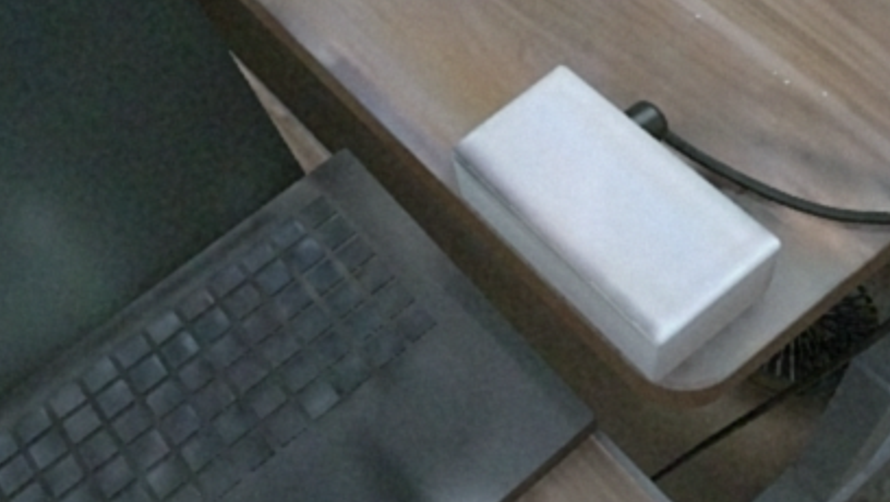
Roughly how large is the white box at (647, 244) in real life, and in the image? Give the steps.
True size ≈ 14.3 cm
Edge pixels: (506, 106), (727, 322)
Size in the image = sqrt((727 - 506)^2 + (322 - 106)^2) = 309 px
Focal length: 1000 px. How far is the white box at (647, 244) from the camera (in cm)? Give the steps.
Depth = focal length * true size / size in the image = 1000 * 14.3 / 309 = 46.3 cm
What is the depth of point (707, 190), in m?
0.437
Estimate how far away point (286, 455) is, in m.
0.486
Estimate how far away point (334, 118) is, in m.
1.673
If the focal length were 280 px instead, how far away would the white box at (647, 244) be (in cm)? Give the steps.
Depth = focal length * true size / size in the image = 280 * 14.3 / 309 = 13.0 cm
